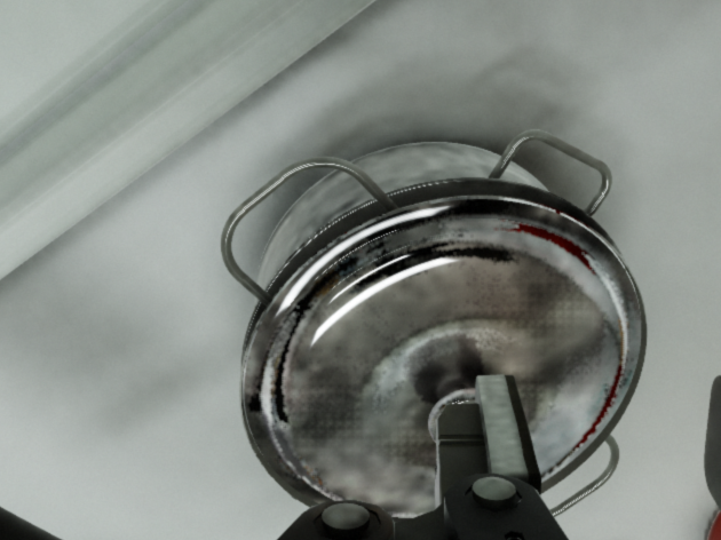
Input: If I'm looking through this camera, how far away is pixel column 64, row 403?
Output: roughly 267 millimetres
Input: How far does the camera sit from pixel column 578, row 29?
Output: roughly 233 millimetres
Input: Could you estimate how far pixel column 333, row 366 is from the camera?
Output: roughly 208 millimetres
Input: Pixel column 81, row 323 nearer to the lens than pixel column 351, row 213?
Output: no
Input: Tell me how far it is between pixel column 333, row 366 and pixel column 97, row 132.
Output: roughly 70 millimetres
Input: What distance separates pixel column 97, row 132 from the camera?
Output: roughly 198 millimetres
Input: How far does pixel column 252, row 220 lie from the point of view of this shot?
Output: roughly 247 millimetres
